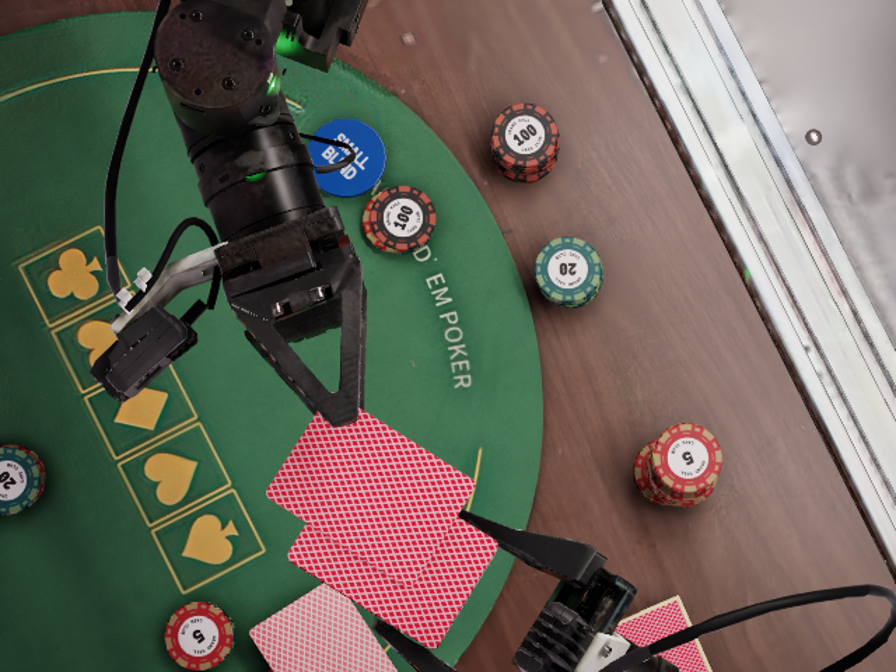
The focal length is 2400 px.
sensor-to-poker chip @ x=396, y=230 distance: 4.8 feet.
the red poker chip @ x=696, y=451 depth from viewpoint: 4.5 feet.
